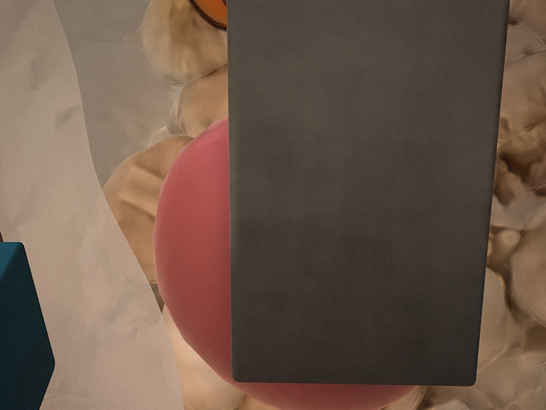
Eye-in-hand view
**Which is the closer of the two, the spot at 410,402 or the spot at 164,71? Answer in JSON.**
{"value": "spot at 410,402"}

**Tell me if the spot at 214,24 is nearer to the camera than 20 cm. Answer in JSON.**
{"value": false}

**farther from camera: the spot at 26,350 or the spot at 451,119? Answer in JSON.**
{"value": "spot at 26,350"}

